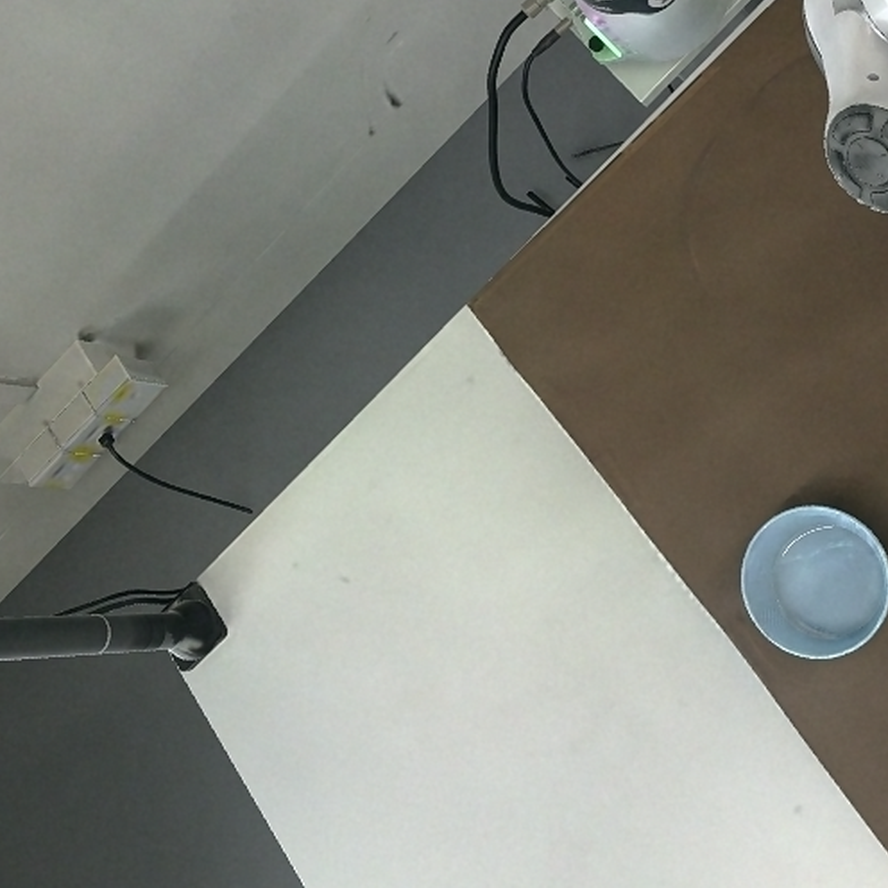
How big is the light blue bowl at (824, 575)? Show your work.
Actual size ~ 12.1 cm
Opposite edges: (761, 526), (871, 637)
Size in pixels = sqrt((871 - 761)**2 + (637 - 526)**2) = 156 px
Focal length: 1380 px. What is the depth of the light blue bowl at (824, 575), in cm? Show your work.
Depth = focal length * actual size / size in pixels = 1380 * 12.1 / 156 = 107.0 cm
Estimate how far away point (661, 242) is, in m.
1.25
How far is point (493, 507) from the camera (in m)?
1.29
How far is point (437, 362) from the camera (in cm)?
133.5
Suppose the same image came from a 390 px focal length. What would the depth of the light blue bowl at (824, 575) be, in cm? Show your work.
Depth = focal length * actual size / size in pixels = 390 * 12.1 / 156 = 30.2 cm
